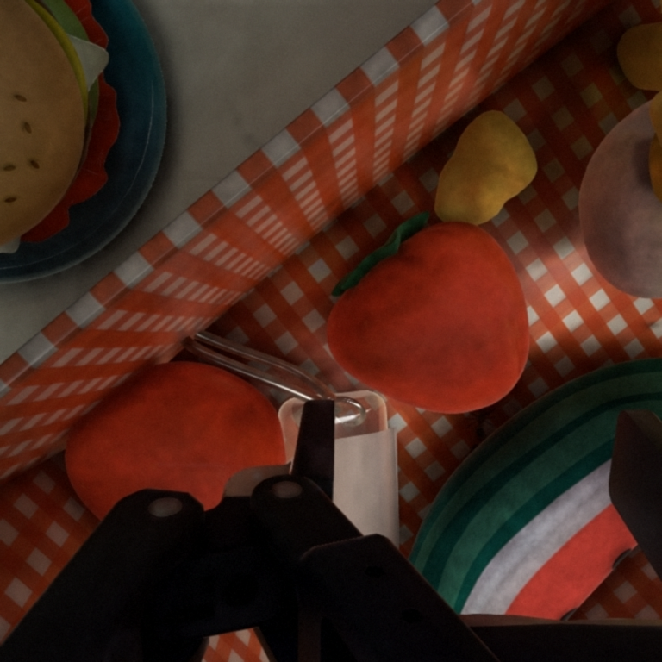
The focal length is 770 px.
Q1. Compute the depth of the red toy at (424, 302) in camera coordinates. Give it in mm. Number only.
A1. 185

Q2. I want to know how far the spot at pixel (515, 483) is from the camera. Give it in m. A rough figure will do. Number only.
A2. 0.20

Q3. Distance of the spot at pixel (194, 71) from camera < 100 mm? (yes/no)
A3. No.

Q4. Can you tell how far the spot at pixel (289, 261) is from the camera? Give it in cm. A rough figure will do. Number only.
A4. 22

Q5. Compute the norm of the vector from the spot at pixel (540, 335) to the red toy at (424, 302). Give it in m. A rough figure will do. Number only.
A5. 0.07

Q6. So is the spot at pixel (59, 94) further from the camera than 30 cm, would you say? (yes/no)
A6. No.

